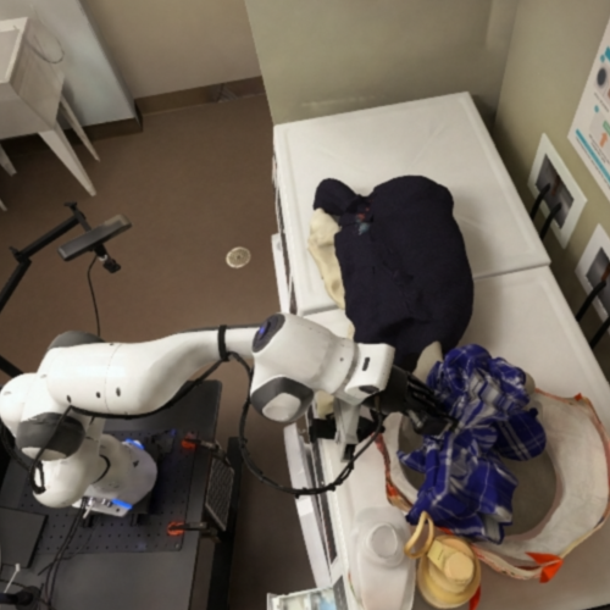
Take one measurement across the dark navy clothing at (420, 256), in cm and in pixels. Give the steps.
Actual size ≈ 29.5 cm
Endpoints: (341, 277), (464, 245)
Apparent size = √((464 - 341)² + (277 - 245)²) = 127 px
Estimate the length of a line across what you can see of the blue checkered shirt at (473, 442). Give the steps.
Actual size ≈ 29.0 cm
Endpoints: (439, 526), (506, 361)
Apparent size = √((506 - 439)² + (526 - 361)²) = 178 px
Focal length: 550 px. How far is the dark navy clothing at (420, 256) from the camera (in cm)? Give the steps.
Distance from the camera = focal length · actual size / apparent size = 550 · 29.5 / 127 = 127.8 cm
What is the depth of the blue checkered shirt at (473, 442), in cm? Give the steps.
Distance from the camera = focal length · actual size / apparent size = 550 · 29.0 / 178 = 89.6 cm
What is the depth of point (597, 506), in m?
0.940
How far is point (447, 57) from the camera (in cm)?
173.7
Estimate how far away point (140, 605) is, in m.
1.339
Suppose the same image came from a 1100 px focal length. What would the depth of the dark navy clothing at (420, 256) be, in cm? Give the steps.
Distance from the camera = focal length · actual size / apparent size = 1100 · 29.5 / 127 = 255.5 cm
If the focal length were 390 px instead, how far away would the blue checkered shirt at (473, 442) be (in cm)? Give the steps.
Distance from the camera = focal length · actual size / apparent size = 390 · 29.0 / 178 = 63.5 cm
